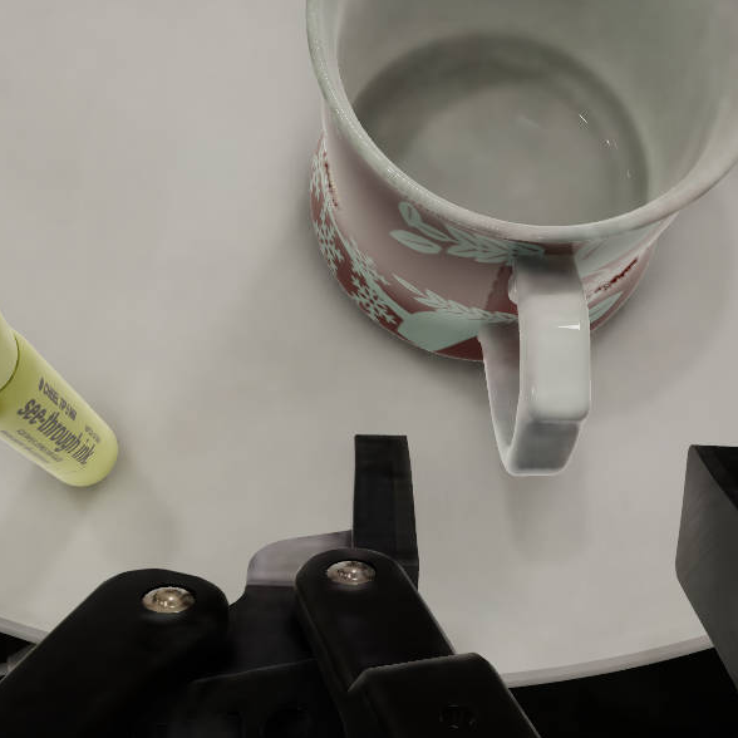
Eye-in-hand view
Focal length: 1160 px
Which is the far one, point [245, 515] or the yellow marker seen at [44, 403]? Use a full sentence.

Between point [245, 515] and the yellow marker seen at [44, 403], the greater distance from the camera belongs to point [245, 515].

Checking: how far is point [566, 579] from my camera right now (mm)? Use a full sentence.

The camera depth at point [566, 579] is 284 mm.

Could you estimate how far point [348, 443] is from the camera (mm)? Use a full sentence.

Measured from the camera, point [348, 443] is 290 mm away.

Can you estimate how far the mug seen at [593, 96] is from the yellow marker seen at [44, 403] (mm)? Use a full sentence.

The segment joining the yellow marker seen at [44, 403] and the mug seen at [593, 96] has a length of 168 mm.

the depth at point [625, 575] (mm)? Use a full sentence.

Point [625, 575] is at a depth of 284 mm.

